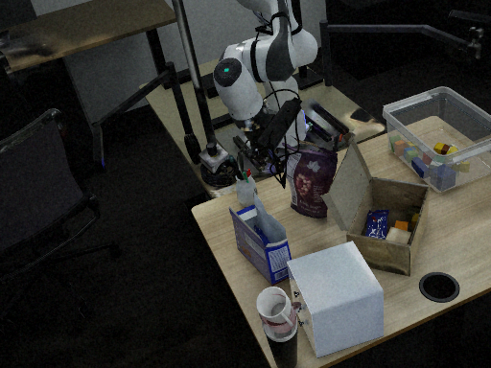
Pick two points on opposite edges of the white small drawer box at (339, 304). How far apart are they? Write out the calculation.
Real size ~ 22.6 cm
Opposite edges: (321, 250), (353, 345)
Apparent size = sqrt((353 - 321)**2 + (345 - 250)**2) = 100 px
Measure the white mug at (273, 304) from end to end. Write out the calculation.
Real size ~ 7.1 cm
Opposite edges: (271, 286), (275, 322)
Apparent size = sqrt((275 - 271)**2 + (322 - 286)**2) = 36 px
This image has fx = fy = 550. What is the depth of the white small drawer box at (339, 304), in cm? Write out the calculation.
Distance = focal length * real size / apparent size = 550 * 22.6 / 100 = 124.3 cm
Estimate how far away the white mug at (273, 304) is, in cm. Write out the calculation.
Distance = focal length * real size / apparent size = 550 * 7.1 / 36 = 108.5 cm
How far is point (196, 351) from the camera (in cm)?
233.8
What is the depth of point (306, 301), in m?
1.178
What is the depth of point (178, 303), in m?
2.554
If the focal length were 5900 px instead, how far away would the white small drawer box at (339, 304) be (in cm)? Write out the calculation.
Distance = focal length * real size / apparent size = 5900 * 22.6 / 100 = 1333.4 cm
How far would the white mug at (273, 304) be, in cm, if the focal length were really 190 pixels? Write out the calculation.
Distance = focal length * real size / apparent size = 190 * 7.1 / 36 = 37.5 cm
